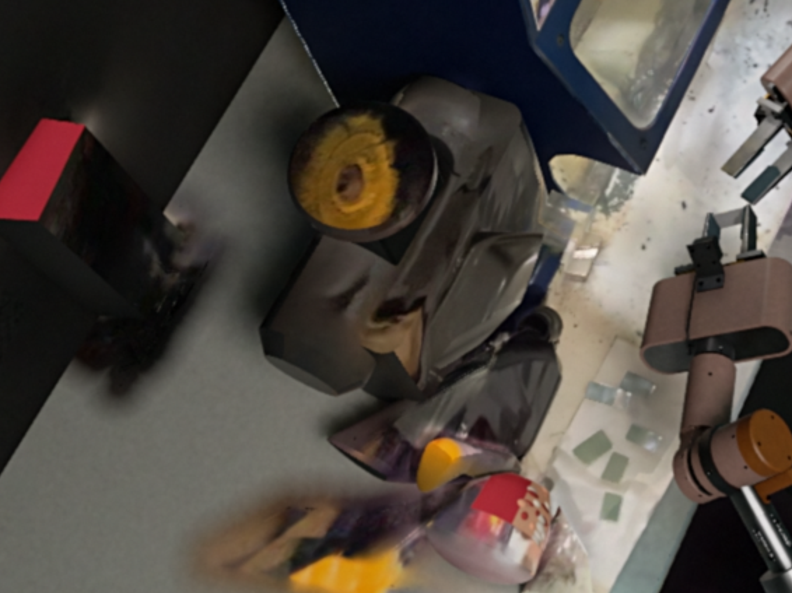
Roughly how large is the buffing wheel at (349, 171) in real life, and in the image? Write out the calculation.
Real size ~ 13.8 cm
Edge pixels: (287, 171), (436, 171)
Size in pixels = 436 - 287 = 149 px
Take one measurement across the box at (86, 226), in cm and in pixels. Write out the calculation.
Real size ~ 13.5 cm
Edge pixels: (46, 275), (130, 176)
Size in pixels = sqrt((130 - 46)**2 + (275 - 176)**2) = 130 px
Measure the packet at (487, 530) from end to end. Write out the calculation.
Real size ~ 10.9 cm
Edge pixels: (470, 576), (510, 472)
Size in pixels = sqrt((510 - 470)**2 + (576 - 472)**2) = 111 px
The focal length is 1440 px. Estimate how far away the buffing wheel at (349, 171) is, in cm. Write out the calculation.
Depth = focal length * real size / size in pixels = 1440 * 13.8 / 149 = 133.4 cm
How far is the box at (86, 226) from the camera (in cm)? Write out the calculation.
Depth = focal length * real size / size in pixels = 1440 * 13.5 / 130 = 149.5 cm
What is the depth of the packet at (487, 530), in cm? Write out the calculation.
Depth = focal length * real size / size in pixels = 1440 * 10.9 / 111 = 141.4 cm
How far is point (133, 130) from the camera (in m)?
1.567
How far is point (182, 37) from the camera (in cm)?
158.7
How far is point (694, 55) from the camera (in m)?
1.477
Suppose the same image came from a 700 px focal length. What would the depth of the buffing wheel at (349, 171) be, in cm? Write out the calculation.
Depth = focal length * real size / size in pixels = 700 * 13.8 / 149 = 64.8 cm
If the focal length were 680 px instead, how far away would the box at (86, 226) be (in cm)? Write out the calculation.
Depth = focal length * real size / size in pixels = 680 * 13.5 / 130 = 70.6 cm
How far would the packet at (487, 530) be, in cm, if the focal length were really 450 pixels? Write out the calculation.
Depth = focal length * real size / size in pixels = 450 * 10.9 / 111 = 44.2 cm
